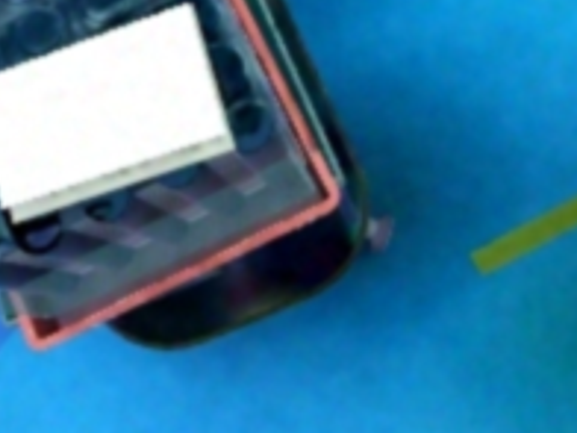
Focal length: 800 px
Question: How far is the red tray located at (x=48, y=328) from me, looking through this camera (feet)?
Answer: 3.0ft

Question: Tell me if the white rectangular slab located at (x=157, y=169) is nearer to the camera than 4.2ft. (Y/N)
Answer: Y

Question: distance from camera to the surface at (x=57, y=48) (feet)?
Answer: 2.5ft

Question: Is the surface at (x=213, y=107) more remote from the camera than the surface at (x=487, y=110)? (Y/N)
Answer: N

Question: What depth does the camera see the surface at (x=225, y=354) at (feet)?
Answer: 4.7ft

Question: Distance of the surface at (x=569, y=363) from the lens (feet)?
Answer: 4.4ft

